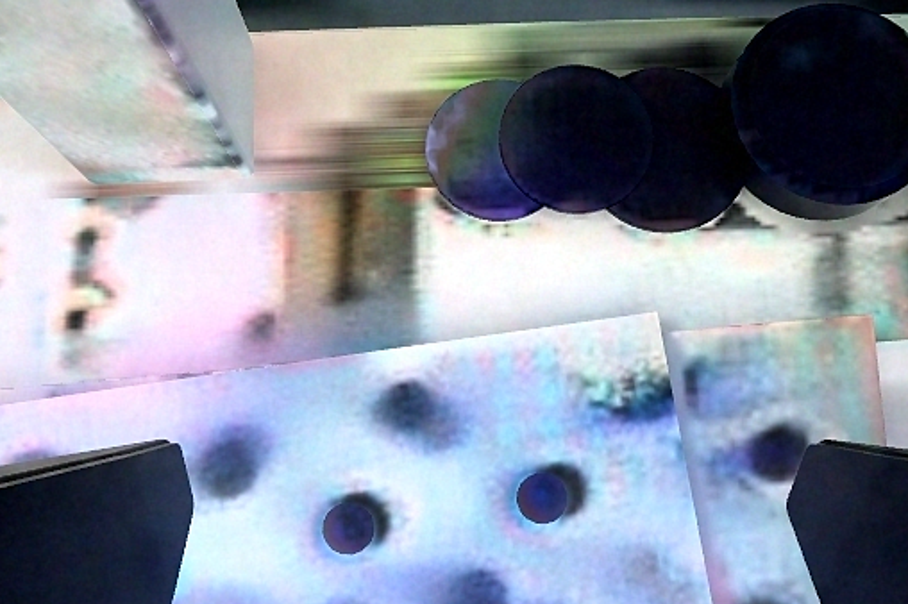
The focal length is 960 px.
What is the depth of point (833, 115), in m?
0.259
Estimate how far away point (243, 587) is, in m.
0.245
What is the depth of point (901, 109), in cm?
25.9
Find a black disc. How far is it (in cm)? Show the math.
Pixel: (683, 199)
Endpoints: (671, 233), (689, 71)
Apparent size = √((689 - 671)² + (233 - 71)²) = 163 px
True size ≈ 4.9 cm
Distance from the camera = focal length · true size / apparent size = 960 · 4.9 / 163 = 28.9 cm
